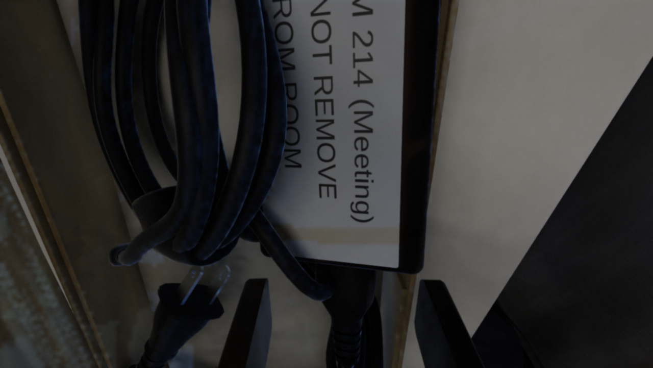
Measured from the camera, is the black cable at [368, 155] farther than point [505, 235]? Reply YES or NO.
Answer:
NO
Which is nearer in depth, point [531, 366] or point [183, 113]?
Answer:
point [183, 113]
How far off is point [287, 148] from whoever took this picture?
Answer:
7.9 cm
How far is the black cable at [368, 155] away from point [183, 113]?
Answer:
4.1 cm
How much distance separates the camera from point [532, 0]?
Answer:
11.4 cm
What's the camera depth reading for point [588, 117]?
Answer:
13.1 cm
